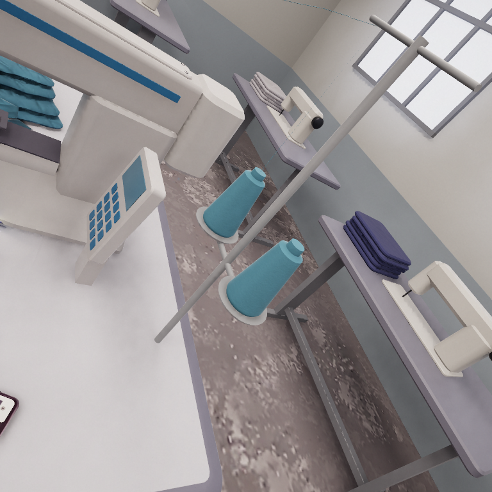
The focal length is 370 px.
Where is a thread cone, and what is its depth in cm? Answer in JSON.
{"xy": [236, 210], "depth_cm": 59.1}
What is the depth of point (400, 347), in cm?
139.6
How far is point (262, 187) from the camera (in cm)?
58.2
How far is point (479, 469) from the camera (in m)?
1.13
